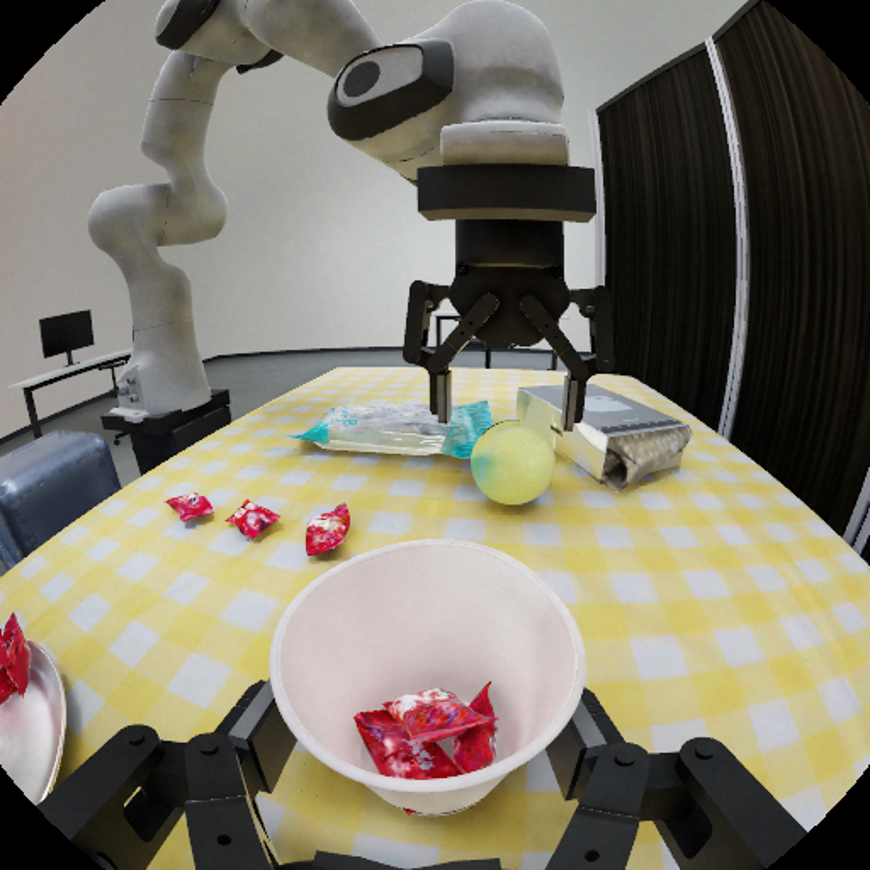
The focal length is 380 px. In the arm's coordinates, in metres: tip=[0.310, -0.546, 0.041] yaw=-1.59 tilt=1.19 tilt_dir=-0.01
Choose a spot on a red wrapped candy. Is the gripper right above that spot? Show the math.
Red wrapped candy: pixel (415, 711)
Going straight down, the gripper lands at: (421, 712)
Gap right in the picture ≈ -0.002 m
Gap up in the picture ≈ 0.002 m
Picture right, in the arm's axes = (cos(yaw), sin(yaw)) = (cos(-1.59), sin(-1.59)) = (-0.019, -1.000)
Picture up, in the arm's axes = (-sin(yaw), cos(yaw)) = (1.000, -0.019)
Move = gap right × picture right + gap up × picture up = -0.002 × (-0.019, -1.000) + 0.002 × (1.000, -0.019) = (0.002, 0.002) m
Goal = tip + move = (0.310, -0.546) + (0.002, 0.002) = (0.312, -0.544) m
Distance to move = √(0.002² + 0.002²) = 0.003 m
Lined up (within 0.02 m)? 0.003 < 0.02, so yes
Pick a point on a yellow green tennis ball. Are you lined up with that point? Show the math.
Yellow green tennis ball: pixel (517, 461)
Going straight down, the gripper lands at: (421, 712)
Gap right in the picture ≈ 0.061 m
Gap up in the picture ≈ 0.172 m
Picture right, in the arm's axes = (cos(yaw), sin(yaw)) = (cos(-1.59), sin(-1.59)) = (-0.019, -1.000)
Picture up, in the arm's axes = (-sin(yaw), cos(yaw)) = (1.000, -0.019)
Move = gap right × picture right + gap up × picture up = 0.061 × (-0.019, -1.000) + 0.172 × (1.000, -0.019) = (0.171, -0.064) m
Goal = tip + move = (0.310, -0.546) + (0.171, -0.064) = (0.481, -0.610) m
Distance to move = √(0.171² + (-0.064)²) = 0.183 m
Lined up (within 0.02 m)? 0.183 ≥ 0.02, so no
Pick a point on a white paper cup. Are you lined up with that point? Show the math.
White paper cup: pixel (510, 619)
Going straight down, the gripper lands at: (421, 712)
Gap right in the picture ≈ 0.029 m
Gap up in the picture ≈ 0.018 m
Picture right, in the arm's axes = (cos(yaw), sin(yaw)) = (cos(-1.59), sin(-1.59)) = (-0.019, -1.000)
Picture up, in the arm's axes = (-sin(yaw), cos(yaw)) = (1.000, -0.019)
Move = gap right × picture right + gap up × picture up = 0.029 × (-0.019, -1.000) + 0.018 × (1.000, -0.019) = (0.017, -0.029) m
Goal = tip + move = (0.310, -0.546) + (0.017, -0.029) = (0.327, -0.575) m
Distance to move = √(0.017² + (-0.029)²) = 0.034 m
Lined up (within 0.02 m)? 0.034 ≥ 0.02, so no
